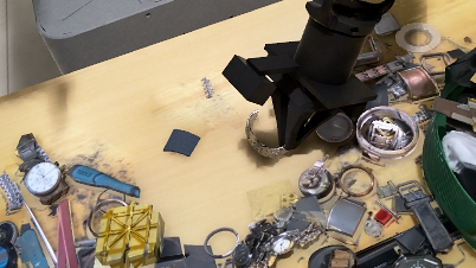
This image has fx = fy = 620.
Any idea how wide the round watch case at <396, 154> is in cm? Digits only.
6.3
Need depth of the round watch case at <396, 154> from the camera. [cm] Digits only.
63.5
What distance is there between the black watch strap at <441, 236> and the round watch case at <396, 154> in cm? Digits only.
9.7
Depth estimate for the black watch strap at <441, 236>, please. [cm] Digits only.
56.9
